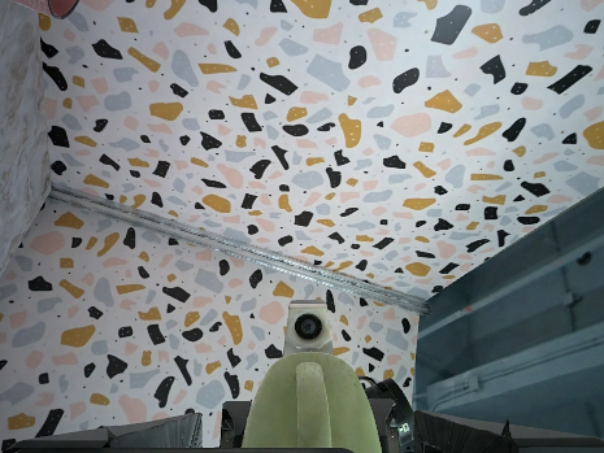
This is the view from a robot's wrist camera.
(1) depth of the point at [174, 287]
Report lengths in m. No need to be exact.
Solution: Depth: 1.01 m.
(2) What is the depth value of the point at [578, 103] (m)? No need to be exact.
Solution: Close to 0.67 m.
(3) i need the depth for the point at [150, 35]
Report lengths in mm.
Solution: It's about 667 mm away.
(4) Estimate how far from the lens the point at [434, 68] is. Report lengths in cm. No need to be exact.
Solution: It's roughly 66 cm from the lens.
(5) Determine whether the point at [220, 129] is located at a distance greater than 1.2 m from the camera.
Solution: nope
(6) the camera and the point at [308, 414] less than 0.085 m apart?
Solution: nope
